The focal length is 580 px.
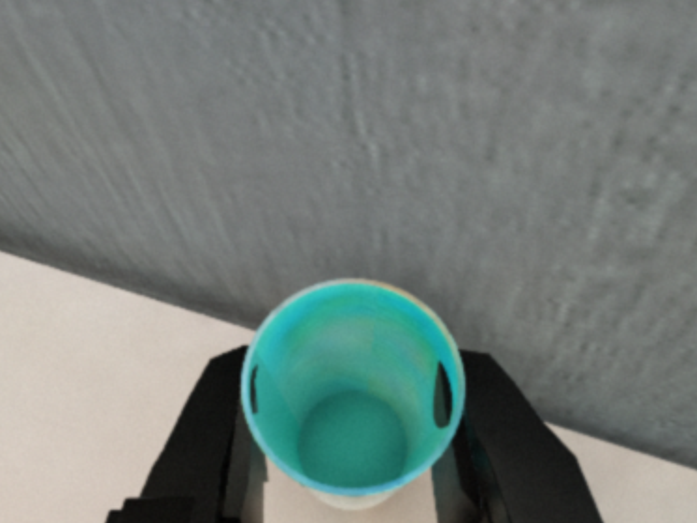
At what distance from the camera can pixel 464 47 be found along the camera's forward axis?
8.7 cm

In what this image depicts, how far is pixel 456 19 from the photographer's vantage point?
8.3cm

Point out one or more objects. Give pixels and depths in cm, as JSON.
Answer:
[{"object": "teal cup", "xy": [339, 365], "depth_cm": 14.2}]

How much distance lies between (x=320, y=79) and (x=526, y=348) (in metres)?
0.095

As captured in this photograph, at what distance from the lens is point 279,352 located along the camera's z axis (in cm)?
12.0

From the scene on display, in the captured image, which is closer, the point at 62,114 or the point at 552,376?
the point at 62,114

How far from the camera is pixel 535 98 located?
0.090 meters

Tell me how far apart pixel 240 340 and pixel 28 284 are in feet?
0.279

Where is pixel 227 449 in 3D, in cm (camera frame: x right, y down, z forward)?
(-2.1, 3.2, 9.9)

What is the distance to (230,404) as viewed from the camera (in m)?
0.106

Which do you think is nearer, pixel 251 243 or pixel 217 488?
pixel 217 488

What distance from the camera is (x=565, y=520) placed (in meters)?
0.081

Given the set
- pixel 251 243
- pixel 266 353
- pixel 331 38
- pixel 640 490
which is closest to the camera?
pixel 331 38

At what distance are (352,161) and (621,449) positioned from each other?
0.449 feet

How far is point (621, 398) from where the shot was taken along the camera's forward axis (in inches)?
6.41

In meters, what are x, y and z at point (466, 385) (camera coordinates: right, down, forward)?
(0.022, 0.023, 0.108)

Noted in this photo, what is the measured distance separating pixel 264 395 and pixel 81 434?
10.4 cm

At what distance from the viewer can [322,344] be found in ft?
0.431
